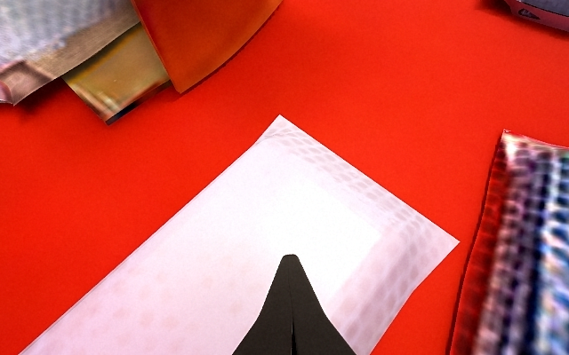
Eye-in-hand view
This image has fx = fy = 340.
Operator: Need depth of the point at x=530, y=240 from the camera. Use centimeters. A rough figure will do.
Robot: 18
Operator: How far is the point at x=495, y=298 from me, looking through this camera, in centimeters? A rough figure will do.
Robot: 17
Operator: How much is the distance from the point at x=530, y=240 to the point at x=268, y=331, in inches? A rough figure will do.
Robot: 7
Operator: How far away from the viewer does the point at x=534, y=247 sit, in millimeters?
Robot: 174
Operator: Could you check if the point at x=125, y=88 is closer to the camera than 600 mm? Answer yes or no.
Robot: yes
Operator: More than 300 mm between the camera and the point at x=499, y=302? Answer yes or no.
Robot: no
